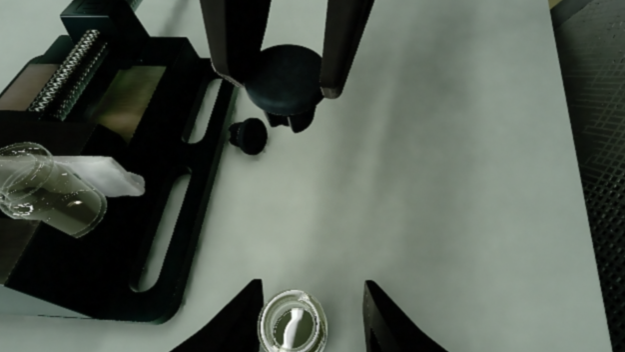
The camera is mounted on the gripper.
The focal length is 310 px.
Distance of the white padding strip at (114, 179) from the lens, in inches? 4.2 in.
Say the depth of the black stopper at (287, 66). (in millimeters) 67 mm.
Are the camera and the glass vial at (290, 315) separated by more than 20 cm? No.
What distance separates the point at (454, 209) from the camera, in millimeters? 141 mm.
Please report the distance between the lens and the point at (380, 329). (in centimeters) 7.9 cm.
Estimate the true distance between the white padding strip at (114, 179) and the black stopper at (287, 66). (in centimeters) 8.0 cm.
